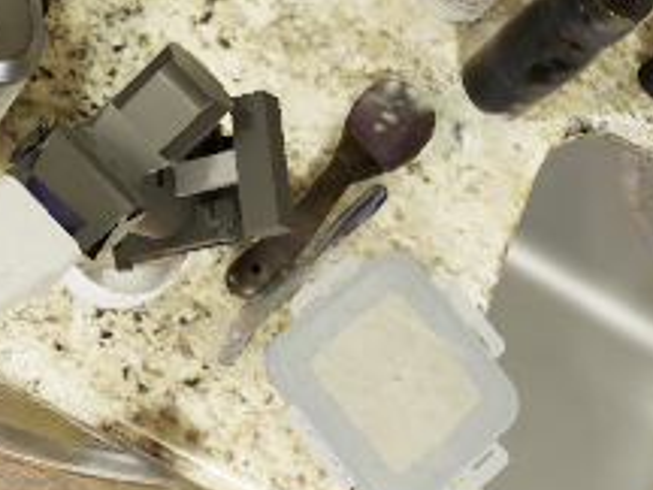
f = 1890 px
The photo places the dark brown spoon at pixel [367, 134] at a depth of 5.2 ft.
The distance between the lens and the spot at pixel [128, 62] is 5.0 ft.
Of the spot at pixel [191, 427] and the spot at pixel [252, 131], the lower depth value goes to the spot at pixel [252, 131].
